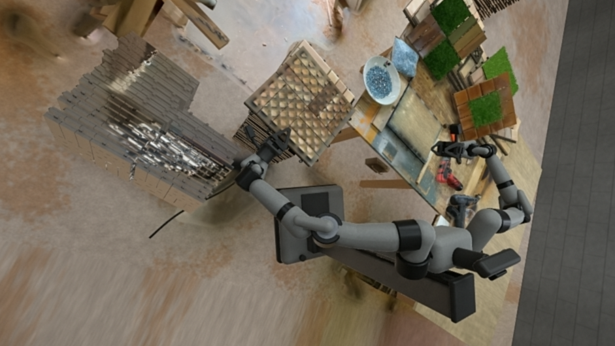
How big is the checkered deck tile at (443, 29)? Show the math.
True size ≈ 29.7 cm
Edges: (429, 13), (467, 55)
Size in pixels = sqrt((467 - 429)^2 + (55 - 13)^2) = 57 px
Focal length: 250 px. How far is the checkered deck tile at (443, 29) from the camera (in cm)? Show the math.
Depth = focal length * true size / size in pixels = 250 * 29.7 / 57 = 130.3 cm
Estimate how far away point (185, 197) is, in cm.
117.5
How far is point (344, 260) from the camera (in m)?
1.295
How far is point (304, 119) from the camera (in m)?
0.922
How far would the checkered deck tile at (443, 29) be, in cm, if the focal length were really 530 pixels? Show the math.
Depth = focal length * true size / size in pixels = 530 * 29.7 / 57 = 276.2 cm
